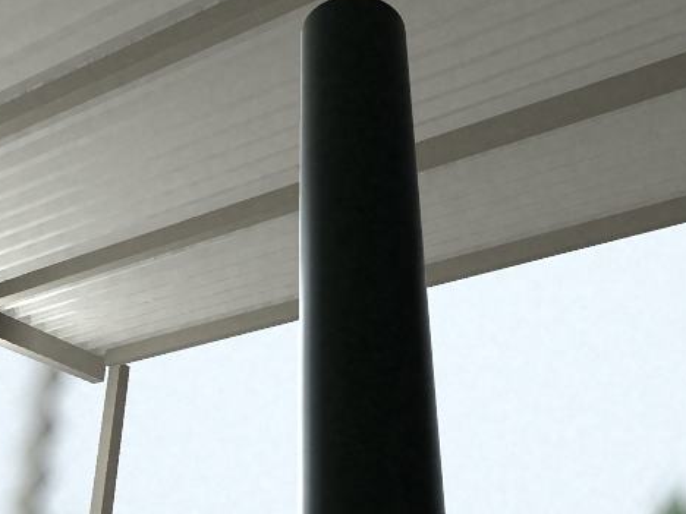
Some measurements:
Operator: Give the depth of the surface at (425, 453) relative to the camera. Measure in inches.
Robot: 8.3 in
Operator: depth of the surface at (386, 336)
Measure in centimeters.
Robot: 22.2 cm
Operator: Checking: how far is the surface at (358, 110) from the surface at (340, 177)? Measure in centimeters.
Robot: 2.8 cm
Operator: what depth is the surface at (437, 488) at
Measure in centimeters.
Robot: 21.0 cm
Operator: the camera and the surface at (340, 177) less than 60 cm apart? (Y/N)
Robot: Y
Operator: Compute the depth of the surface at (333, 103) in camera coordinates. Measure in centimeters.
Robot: 26.7 cm
